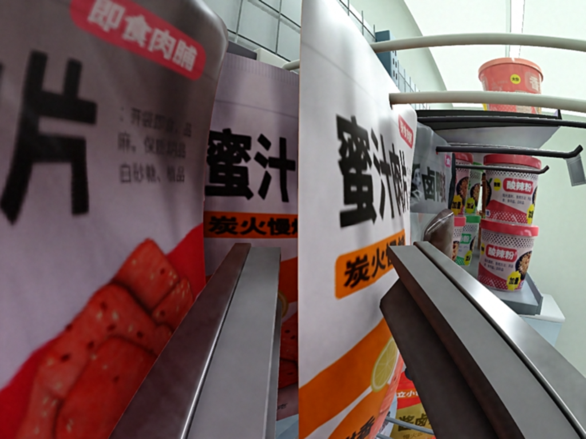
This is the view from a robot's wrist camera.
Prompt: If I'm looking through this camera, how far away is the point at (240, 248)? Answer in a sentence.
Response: The z-distance from the camera to the point at (240, 248) is 65mm.

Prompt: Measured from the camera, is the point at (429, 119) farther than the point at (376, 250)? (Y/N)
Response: Y.

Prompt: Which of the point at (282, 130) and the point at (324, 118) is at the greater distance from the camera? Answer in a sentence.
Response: For the point at (282, 130) versus the point at (324, 118), the deeper object is the point at (282, 130).

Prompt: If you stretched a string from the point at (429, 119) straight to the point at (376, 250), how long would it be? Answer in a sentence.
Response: Going straight from the point at (429, 119) to the point at (376, 250) covers 196mm.

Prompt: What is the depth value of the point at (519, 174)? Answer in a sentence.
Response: Judging by eye, the point at (519, 174) is 334mm from the camera.

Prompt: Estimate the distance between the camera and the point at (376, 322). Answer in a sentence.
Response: The range from the camera to the point at (376, 322) is 75mm.

